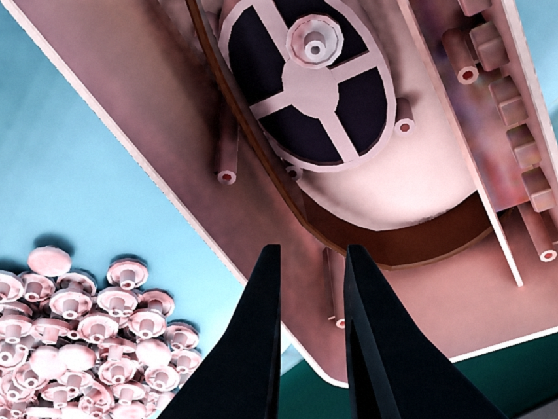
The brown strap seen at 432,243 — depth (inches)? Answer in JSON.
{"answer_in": 9.3}

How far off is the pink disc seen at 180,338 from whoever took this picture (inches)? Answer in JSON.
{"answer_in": 11.3}

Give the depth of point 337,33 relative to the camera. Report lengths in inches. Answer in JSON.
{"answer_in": 7.2}

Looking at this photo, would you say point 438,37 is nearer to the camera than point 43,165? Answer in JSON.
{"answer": true}

